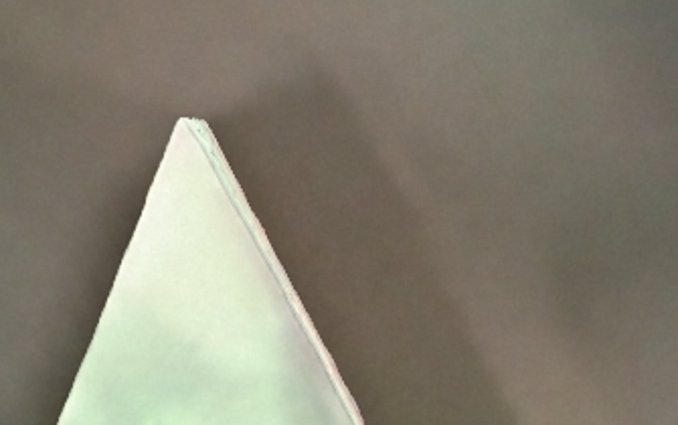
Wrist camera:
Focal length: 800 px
What is the depth value of pixel <162, 221>?
159 mm.
How far is pixel <466, 148> from pixel <215, 73>?
68 mm.
pixel <130, 116> further than 400 mm from cam
Answer yes or no.
No.
how far away is pixel <480, 146> from the camera in this shot
215 mm.
